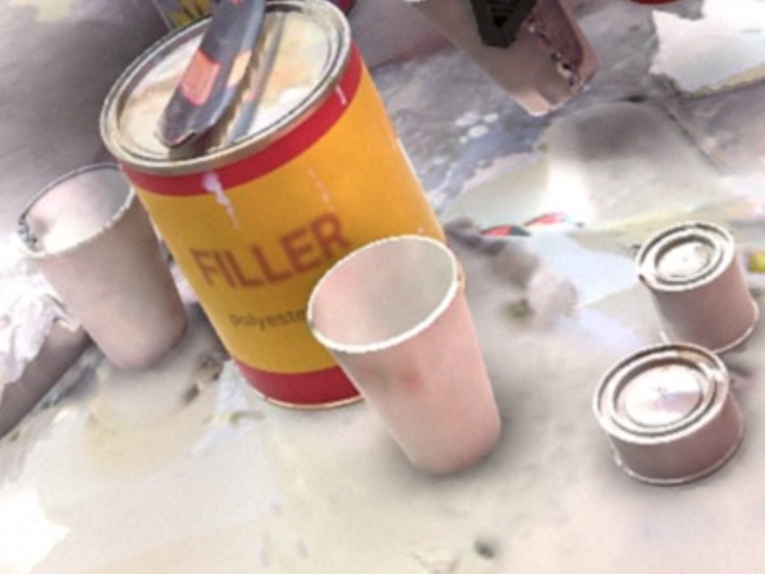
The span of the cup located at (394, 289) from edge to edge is 0.076 meters.
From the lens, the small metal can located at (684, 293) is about 0.909 meters away.
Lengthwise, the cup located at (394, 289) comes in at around 0.135 meters.
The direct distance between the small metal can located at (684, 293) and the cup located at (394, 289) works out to 0.163 meters.
